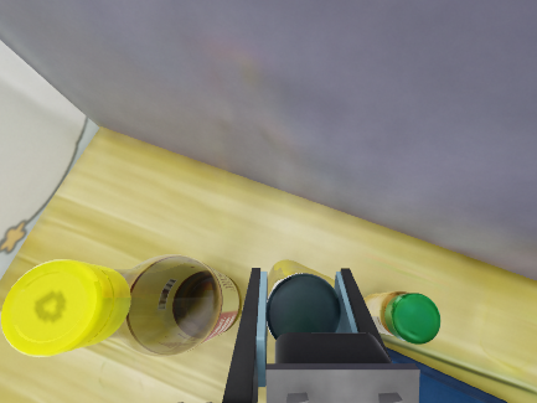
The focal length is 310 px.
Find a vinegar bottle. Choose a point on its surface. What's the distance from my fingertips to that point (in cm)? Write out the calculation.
Where the fingertips would meet: at (299, 294), depth ≈ 14.9 cm
Vinegar bottle: at (159, 304), depth ≈ 13.5 cm
Forward = object depth - fingertip depth = 13.5 - 14.9 = -1.4 cm
Right of the fingertips ≈ -6.3 cm
Down from the fingertips ≈ 0.1 cm
Straight-line distance = √(forward² + right² + down²) = √((-1.4)² + (-6.3)² + 0.1²) = 6.5 cm
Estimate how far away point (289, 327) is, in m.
0.12
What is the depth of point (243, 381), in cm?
9.4
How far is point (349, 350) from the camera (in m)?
0.06
